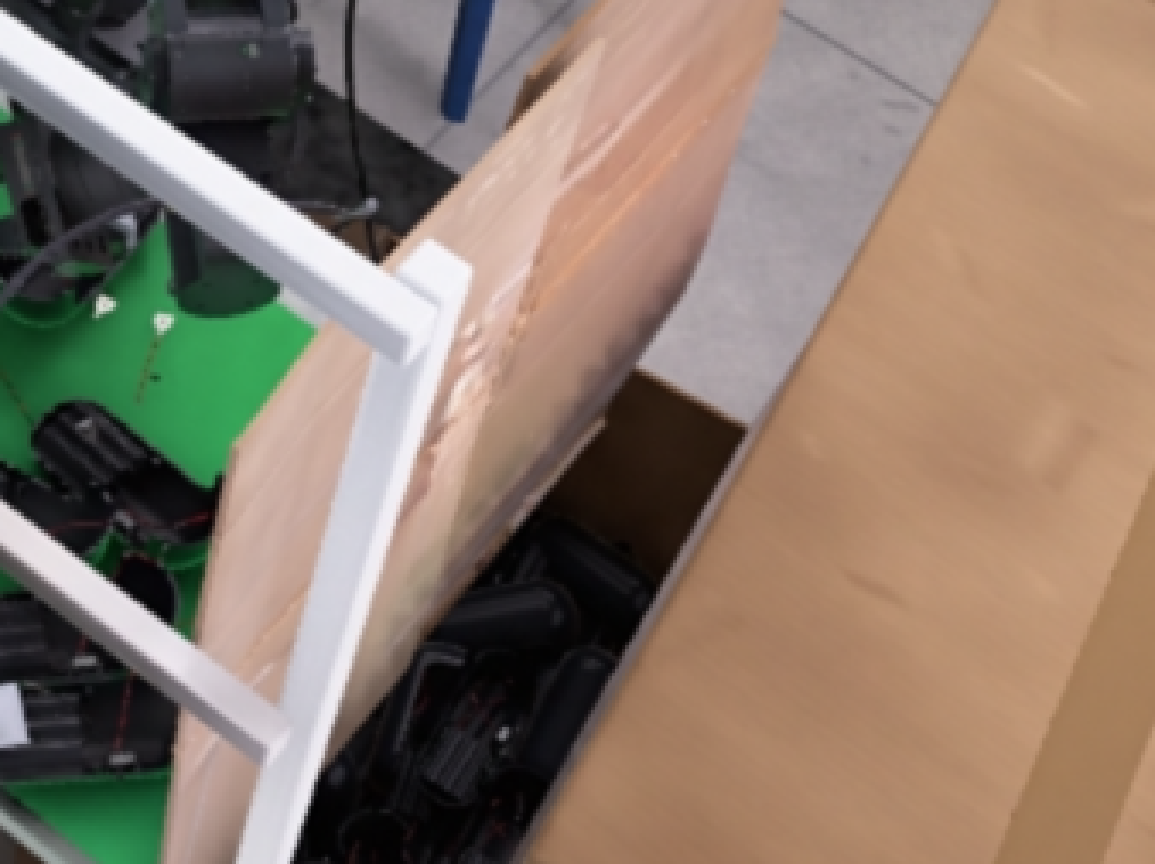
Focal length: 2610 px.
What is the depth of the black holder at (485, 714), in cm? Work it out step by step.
Real span ~ 13.9 cm
Opposite edges: (435, 801), (520, 656)
Apparent span = sqrt((520 - 435)**2 + (801 - 656)**2) = 168 px
Distance = focal length * real span / apparent span = 2610 * 13.9 / 168 = 215.9 cm
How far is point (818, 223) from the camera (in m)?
2.739
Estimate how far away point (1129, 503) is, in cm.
151.0
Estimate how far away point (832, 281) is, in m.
2.691
